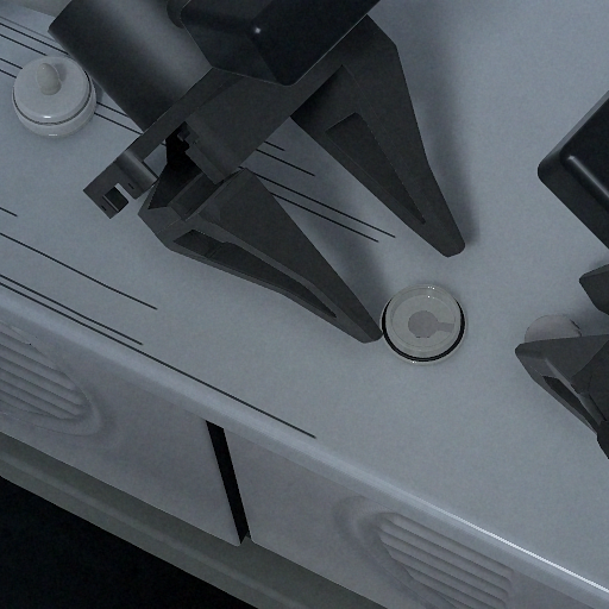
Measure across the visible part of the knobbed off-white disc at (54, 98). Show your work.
Physical span ~ 2.9 cm
Opposite edges: (23, 67), (80, 124)
Span in the image = sqrt((80 - 23)**2 + (124 - 67)**2) = 81 px
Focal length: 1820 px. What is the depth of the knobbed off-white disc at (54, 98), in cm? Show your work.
Distance = focal length * physical span / span in the image = 1820 * 2.9 / 81 = 65.2 cm
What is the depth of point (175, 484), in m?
0.86
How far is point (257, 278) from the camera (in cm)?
60.6
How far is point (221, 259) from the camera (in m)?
0.61
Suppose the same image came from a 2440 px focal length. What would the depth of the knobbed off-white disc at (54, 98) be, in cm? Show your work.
Distance = focal length * physical span / span in the image = 2440 * 2.9 / 81 = 87.4 cm
